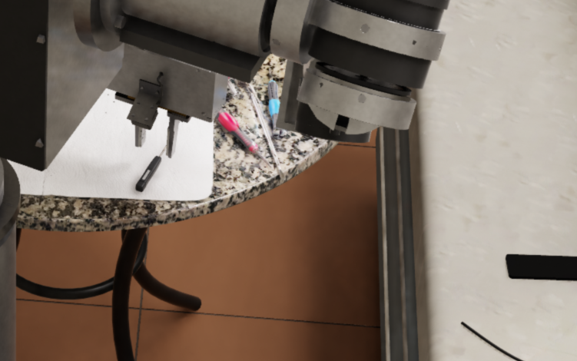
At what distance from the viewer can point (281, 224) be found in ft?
10.805

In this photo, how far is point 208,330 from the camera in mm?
3102

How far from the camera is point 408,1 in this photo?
1.532 meters

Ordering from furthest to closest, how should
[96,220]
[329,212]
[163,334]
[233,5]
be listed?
[329,212]
[163,334]
[96,220]
[233,5]

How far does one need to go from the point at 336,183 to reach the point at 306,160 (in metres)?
1.080

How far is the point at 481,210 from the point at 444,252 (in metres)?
0.099

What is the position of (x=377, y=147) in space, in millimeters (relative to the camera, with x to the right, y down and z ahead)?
(148, -54, 3263)

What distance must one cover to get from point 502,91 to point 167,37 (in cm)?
121.7

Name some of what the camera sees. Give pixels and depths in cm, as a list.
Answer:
- black screwdriver [145, 177]: 223.3 cm

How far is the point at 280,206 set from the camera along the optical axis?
3.326m

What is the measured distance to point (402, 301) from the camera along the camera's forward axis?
270.2cm

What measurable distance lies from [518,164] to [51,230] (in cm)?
74.5

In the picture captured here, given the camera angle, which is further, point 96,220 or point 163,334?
point 163,334

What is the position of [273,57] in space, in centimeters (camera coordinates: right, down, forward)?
(-1.8, -15.1, 242.9)

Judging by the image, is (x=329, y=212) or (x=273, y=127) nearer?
(x=273, y=127)

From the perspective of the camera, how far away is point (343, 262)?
3.242 metres

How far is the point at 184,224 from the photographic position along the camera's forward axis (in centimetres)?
327.1

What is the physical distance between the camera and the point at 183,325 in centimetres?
310.6
